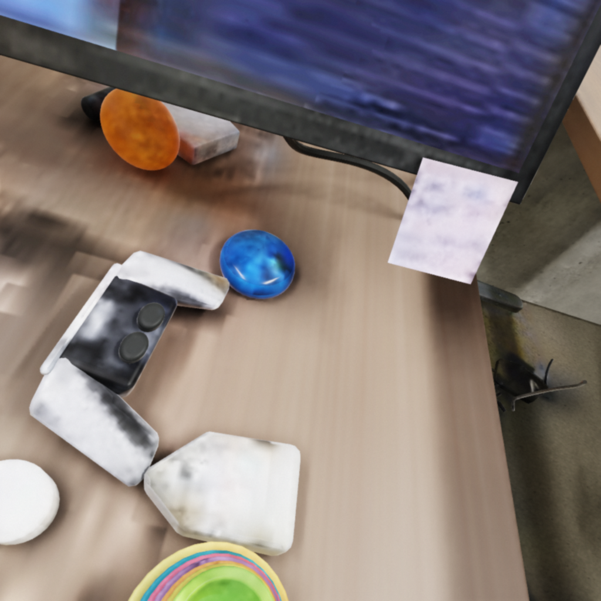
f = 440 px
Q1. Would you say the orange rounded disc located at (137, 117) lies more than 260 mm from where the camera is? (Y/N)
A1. Y

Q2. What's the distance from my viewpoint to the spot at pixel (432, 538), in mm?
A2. The spot at pixel (432, 538) sits about 319 mm away.

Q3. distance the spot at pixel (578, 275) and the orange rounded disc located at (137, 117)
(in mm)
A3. 1574 mm

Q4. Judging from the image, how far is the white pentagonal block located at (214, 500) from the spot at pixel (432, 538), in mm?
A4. Looks like 166 mm.

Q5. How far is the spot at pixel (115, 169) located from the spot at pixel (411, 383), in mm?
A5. About 354 mm, straight-line.

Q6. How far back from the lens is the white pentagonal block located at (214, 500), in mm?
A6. I'd say 262 mm.

